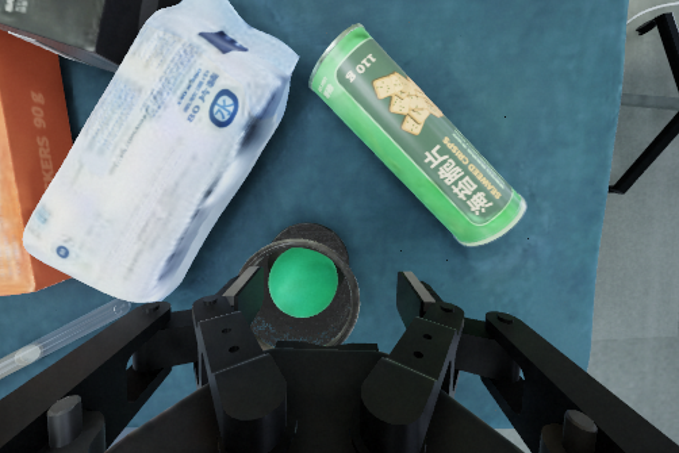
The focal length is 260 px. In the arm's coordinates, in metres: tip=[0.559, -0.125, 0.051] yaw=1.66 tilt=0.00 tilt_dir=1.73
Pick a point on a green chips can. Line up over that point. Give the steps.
Green chips can: pixel (460, 194)
Spot straight below the gripper: (332, 238)
Offset right in the picture: about 0.100 m
Offset up in the picture: about 0.049 m
Picture right, in the arm's axes = (cos(yaw), sin(yaw)) = (cos(1.66), sin(1.66)) = (-0.089, 0.996)
Picture up, in the arm's axes = (-sin(yaw), cos(yaw)) = (-0.996, -0.089)
Move = offset right * picture right + offset up * picture up = 0.100 * (-0.089, 0.996) + 0.049 * (-0.996, -0.089) = (-0.058, 0.095) m
New position = tip + move = (0.559, -0.125) + (-0.058, 0.095) = (0.501, -0.030) m
Length of the move = sqrt((-0.058)^2 + 0.095^2) = 0.111 m
Lined up before the move (within 0.02 m)? 0.111 >= 0.02, so no
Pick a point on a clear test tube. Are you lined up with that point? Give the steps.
Clear test tube: pixel (91, 319)
Spot straight below the gripper: (332, 238)
Offset right in the picture: about -0.236 m
Offset up in the picture: about -0.088 m
Picture right, in the arm's axes = (cos(yaw), sin(yaw)) = (cos(1.66), sin(1.66)) = (-0.089, 0.996)
Picture up, in the arm's axes = (-sin(yaw), cos(yaw)) = (-0.996, -0.089)
Move = offset right * picture right + offset up * picture up = -0.236 * (-0.089, 0.996) + (-0.088) * (-0.996, -0.089) = (0.109, -0.227) m
New position = tip + move = (0.559, -0.125) + (0.109, -0.227) = (0.668, -0.352) m
Length of the move = sqrt(0.109^2 + (-0.227)^2) = 0.252 m
Lined up (within 0.02 m)? 0.252 >= 0.02, so no
